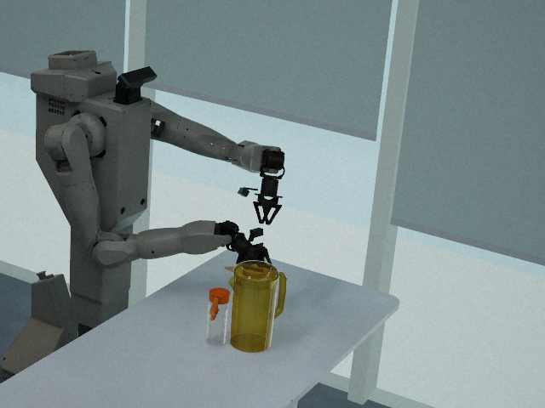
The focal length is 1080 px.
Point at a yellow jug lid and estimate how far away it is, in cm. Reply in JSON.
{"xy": [253, 269], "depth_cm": 352.5}
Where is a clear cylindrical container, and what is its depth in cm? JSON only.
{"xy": [215, 326], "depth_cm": 356.0}
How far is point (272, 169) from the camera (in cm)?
365.6
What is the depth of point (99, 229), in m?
3.821
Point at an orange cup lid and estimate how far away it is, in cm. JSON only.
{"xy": [216, 298], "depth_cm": 352.3}
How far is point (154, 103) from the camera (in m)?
4.061
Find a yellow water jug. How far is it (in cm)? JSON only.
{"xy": [248, 313], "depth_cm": 351.3}
